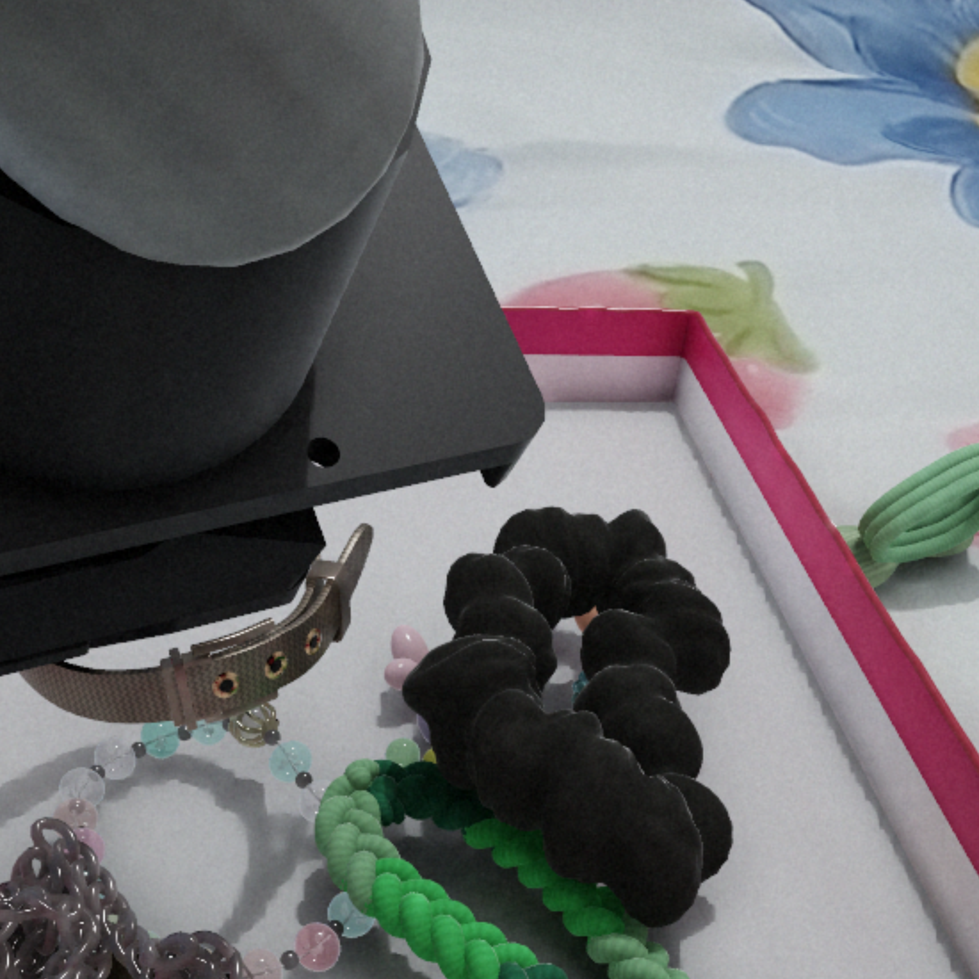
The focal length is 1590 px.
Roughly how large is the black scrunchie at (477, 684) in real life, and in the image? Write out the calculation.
Real size ≈ 6.1 cm
Opposite edges: (450, 565), (697, 775)
Size in the image = √((697 − 450)² + (775 − 565)²) = 324 px
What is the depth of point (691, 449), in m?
0.45
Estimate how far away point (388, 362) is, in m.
0.20
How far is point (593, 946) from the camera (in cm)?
26.8
